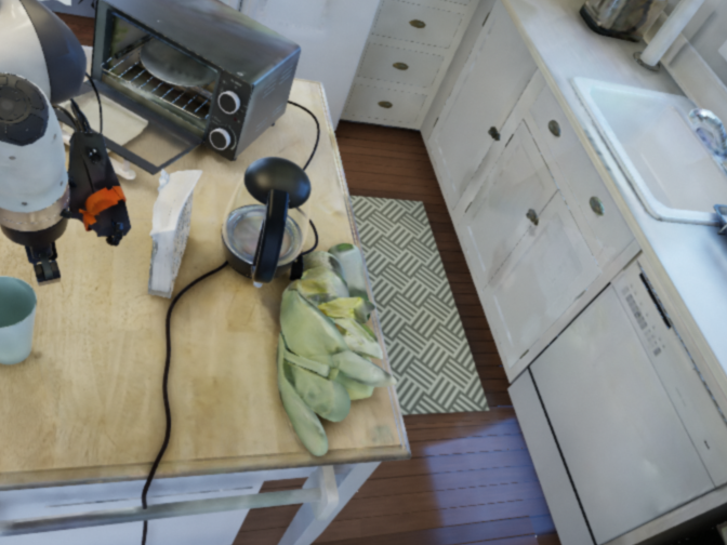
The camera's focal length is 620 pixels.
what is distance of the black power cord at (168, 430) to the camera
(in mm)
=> 944
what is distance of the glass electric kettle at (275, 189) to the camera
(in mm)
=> 1036
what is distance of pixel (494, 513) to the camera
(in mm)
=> 2040
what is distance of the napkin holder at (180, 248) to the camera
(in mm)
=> 1097
